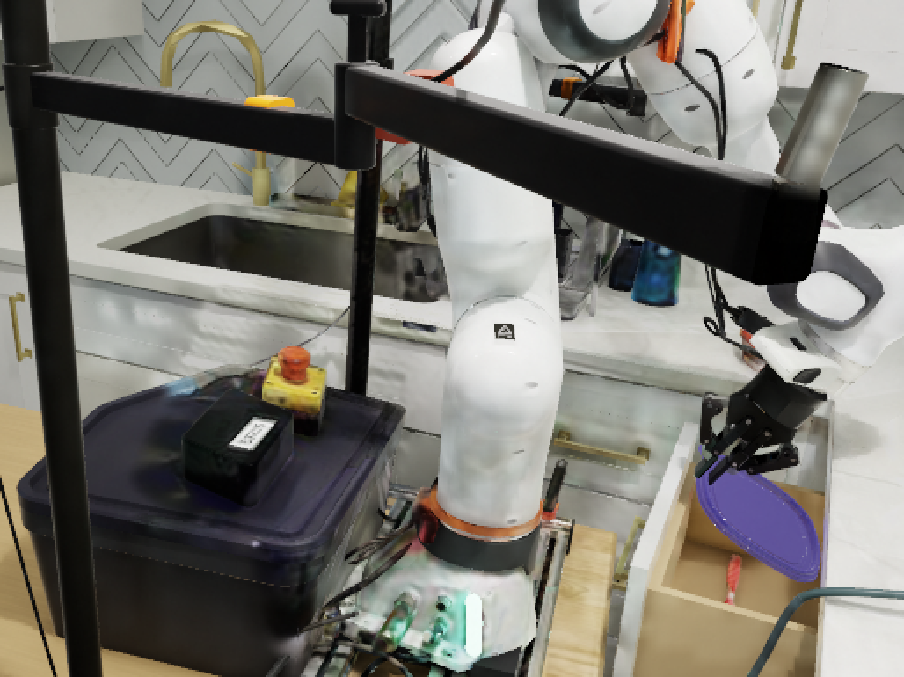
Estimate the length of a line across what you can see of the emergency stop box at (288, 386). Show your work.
Physical size ≈ 7.7 cm
Opposite edges: (264, 381), (325, 396)
Size in pixels = √((325 − 264)² + (396 − 381)²) = 63 px
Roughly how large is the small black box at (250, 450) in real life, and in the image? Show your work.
Physical size ≈ 10.9 cm
Opposite edges: (193, 424), (283, 466)
Size in pixels = √((283 − 193)² + (466 − 424)²) = 99 px
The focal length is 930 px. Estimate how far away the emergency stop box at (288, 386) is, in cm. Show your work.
Distance from the camera = focal length × physical size ÷ size in pixels = 930 × 7.7 ÷ 63 = 113.7 cm
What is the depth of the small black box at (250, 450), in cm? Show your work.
Distance from the camera = focal length × physical size ÷ size in pixels = 930 × 10.9 ÷ 99 = 102.4 cm
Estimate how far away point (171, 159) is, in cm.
242.5
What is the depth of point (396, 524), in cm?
126.4
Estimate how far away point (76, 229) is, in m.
2.045
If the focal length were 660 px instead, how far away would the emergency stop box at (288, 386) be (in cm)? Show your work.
Distance from the camera = focal length × physical size ÷ size in pixels = 660 × 7.7 ÷ 63 = 80.7 cm
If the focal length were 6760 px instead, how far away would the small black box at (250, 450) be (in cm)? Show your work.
Distance from the camera = focal length × physical size ÷ size in pixels = 6760 × 10.9 ÷ 99 = 744.3 cm
